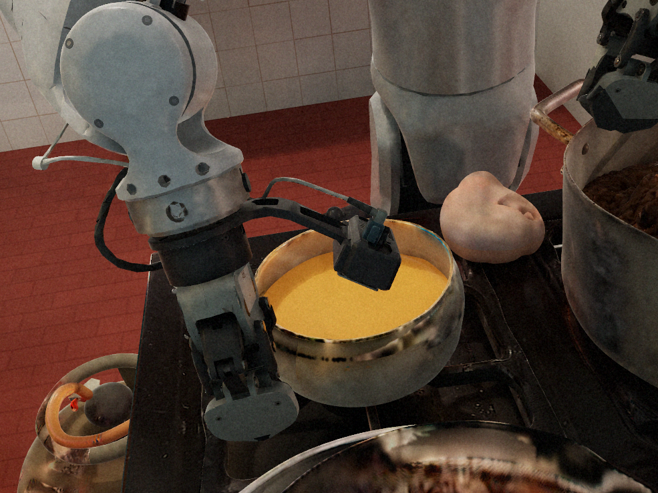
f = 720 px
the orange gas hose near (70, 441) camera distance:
96.5 centimetres
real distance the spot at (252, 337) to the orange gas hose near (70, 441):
62.4 centimetres
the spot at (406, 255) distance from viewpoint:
73.2 centimetres
